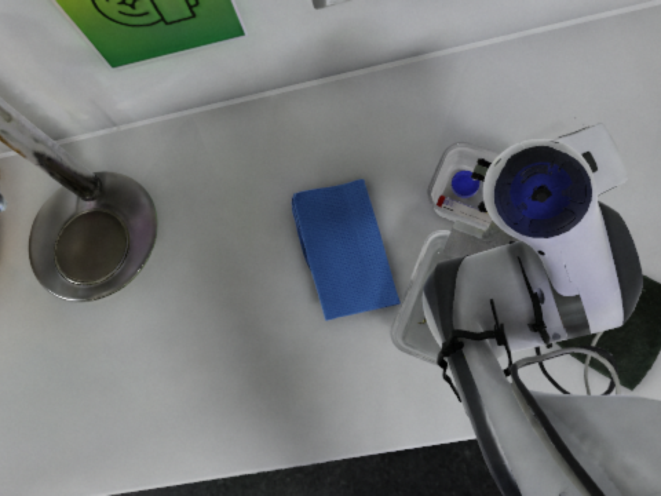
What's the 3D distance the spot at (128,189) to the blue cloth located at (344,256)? 14.9 in.
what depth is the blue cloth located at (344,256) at 30.4 in.
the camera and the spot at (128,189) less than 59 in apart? Yes.
